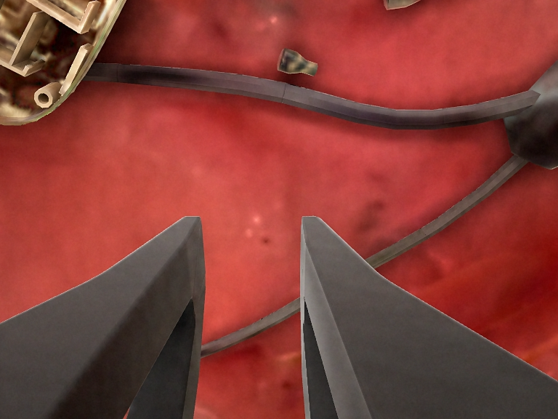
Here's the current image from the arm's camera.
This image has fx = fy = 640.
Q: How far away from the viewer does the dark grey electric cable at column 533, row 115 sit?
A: 155 millimeters
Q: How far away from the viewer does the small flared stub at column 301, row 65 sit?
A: 153 millimeters
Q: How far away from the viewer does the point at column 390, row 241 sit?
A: 178 millimeters
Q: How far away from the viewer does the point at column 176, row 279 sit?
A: 83 millimeters
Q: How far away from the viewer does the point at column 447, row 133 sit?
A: 165 millimeters
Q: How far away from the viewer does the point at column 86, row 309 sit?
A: 63 millimeters
